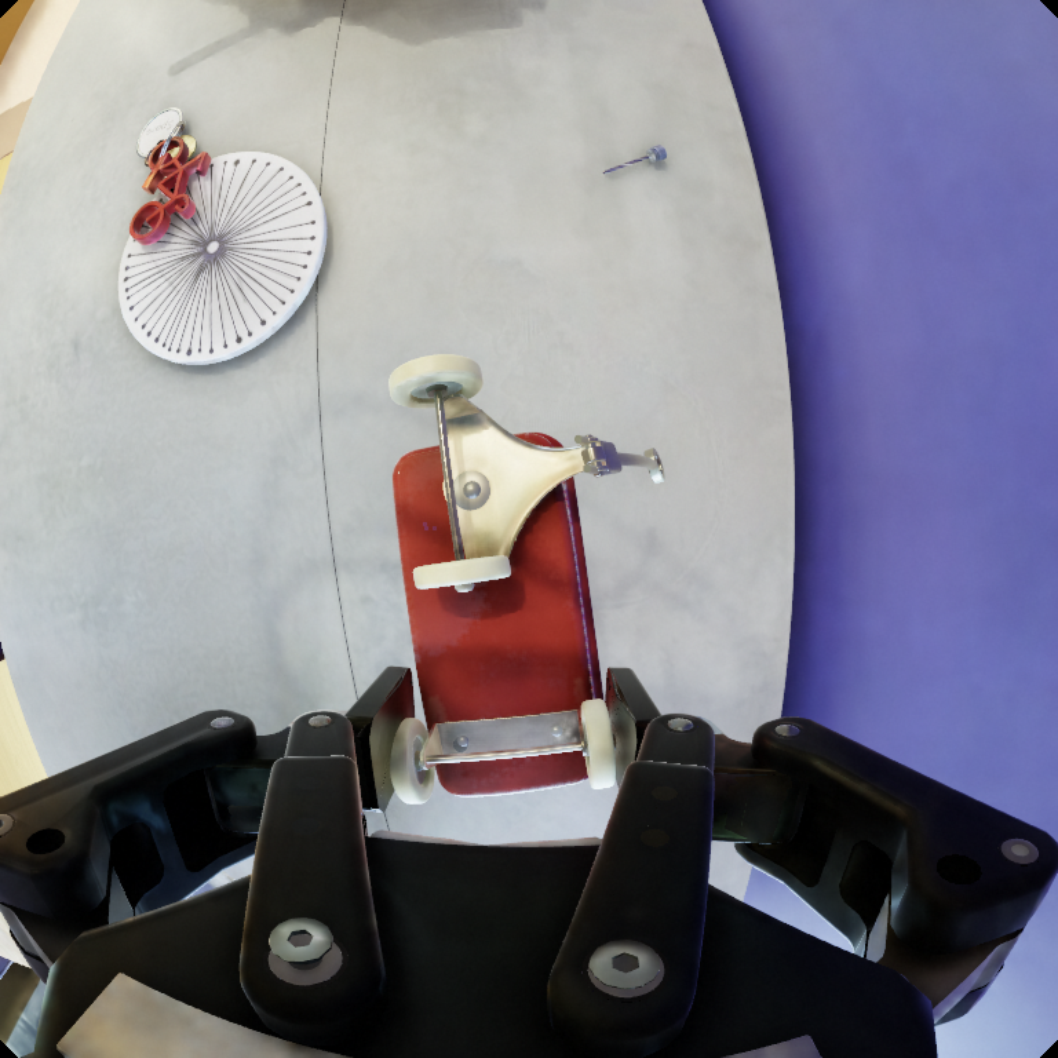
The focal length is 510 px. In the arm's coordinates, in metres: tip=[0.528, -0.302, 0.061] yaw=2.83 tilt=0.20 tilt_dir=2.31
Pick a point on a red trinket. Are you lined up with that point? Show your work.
Red trinket: pixel (181, 148)
Where the gripper would land: (480, 612)
Offset right in the picture ~ -0.142 m
Offset up in the picture ~ 0.217 m
Picture right, in the arm's axes = (cos(yaw), sin(yaw)) = (cos(2.83), sin(2.83)) = (-0.952, 0.307)
Picture up, in the arm's axes = (-sin(yaw), cos(yaw)) = (-0.307, -0.952)
Move = offset right * picture right + offset up * picture up = -0.142 * (-0.952, 0.307) + 0.217 * (-0.307, -0.952) = (0.069, -0.250) m
New position = tip + move = (0.528, -0.302) + (0.069, -0.250) = (0.597, -0.552) m
Distance to move = sqrt(0.069**2 + (-0.250)**2) = 0.259 m
Lined up (within 0.02 m)? 0.259 >= 0.02, so no
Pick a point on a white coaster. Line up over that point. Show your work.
White coaster: pixel (243, 255)
Where the gripper would land: (480, 612)
Offset right in the picture ~ -0.102 m
Offset up in the picture ~ 0.155 m
Picture right, in the arm's axes = (cos(yaw), sin(yaw)) = (cos(2.83), sin(2.83)) = (-0.952, 0.307)
Picture up, in the arm's axes = (-sin(yaw), cos(yaw)) = (-0.307, -0.952)
Move = offset right * picture right + offset up * picture up = -0.102 * (-0.952, 0.307) + 0.155 * (-0.307, -0.952) = (0.050, -0.179) m
New position = tip + move = (0.528, -0.302) + (0.050, -0.179) = (0.578, -0.481) m
Distance to move = sqrt(0.050**2 + (-0.179)**2) = 0.186 m
Lined up before moving (within 0.02 m)? 0.186 >= 0.02, so no
